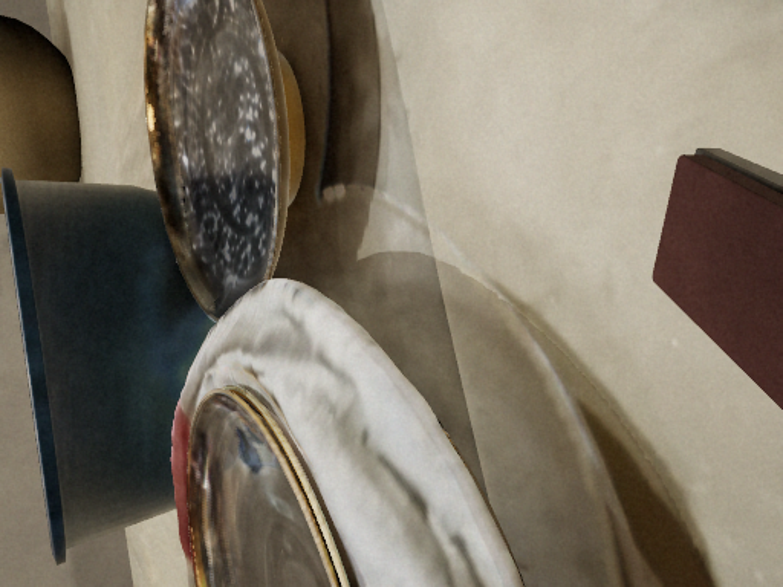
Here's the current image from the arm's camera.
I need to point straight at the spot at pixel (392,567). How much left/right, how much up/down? Lining up the fingers on the spot at pixel (392,567) means moving them 14 mm right and 181 mm down.
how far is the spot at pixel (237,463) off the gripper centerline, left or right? The lateral move that lines the hand up with the spot at pixel (237,463) is 85 mm left.
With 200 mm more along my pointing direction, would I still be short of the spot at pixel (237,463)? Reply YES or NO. YES
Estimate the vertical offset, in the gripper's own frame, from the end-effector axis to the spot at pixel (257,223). Viewed through the wrist-mounted camera, the spot at pixel (257,223) is displaced vertically from the gripper's boresight by 142 mm down.
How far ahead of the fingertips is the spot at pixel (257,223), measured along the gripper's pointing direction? The along-axis distance from the fingertips to the spot at pixel (257,223) works out to 406 mm.
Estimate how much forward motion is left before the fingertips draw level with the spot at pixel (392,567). In the pointing direction, the distance still to close between the jaws and the spot at pixel (392,567) is 101 mm.
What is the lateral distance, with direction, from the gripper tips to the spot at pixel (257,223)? The left/right displacement of the spot at pixel (257,223) relative to the tool tip is 74 mm left.
